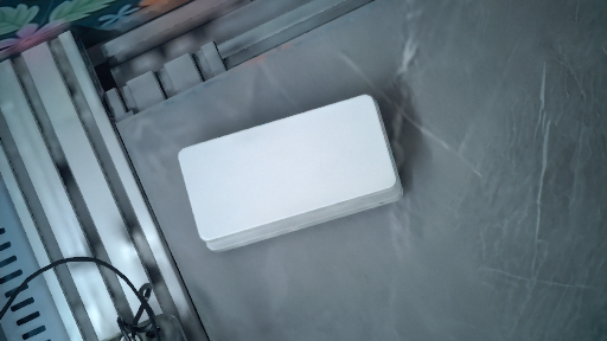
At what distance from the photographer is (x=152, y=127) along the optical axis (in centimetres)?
126.3

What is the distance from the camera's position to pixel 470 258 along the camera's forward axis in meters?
1.225

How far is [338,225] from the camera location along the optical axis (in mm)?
1239

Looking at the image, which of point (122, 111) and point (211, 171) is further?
point (122, 111)

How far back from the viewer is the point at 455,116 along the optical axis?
123.7 centimetres

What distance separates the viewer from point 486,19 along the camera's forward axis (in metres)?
1.243

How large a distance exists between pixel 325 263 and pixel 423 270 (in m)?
0.069

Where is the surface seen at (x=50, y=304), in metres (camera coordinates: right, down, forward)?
(-0.180, 0.096, 1.255)

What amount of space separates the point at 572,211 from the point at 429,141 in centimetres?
11.0

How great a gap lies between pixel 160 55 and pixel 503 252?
296 millimetres

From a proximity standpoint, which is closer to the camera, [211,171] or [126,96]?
[211,171]

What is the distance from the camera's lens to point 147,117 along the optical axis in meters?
1.264

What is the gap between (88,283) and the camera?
4.113 feet

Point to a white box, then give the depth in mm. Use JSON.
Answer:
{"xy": [337, 173], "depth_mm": 1189}

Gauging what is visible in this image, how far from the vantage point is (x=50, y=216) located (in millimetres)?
1263

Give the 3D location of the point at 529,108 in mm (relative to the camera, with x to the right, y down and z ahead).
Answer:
(158, -43, 1232)

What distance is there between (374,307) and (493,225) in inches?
3.97
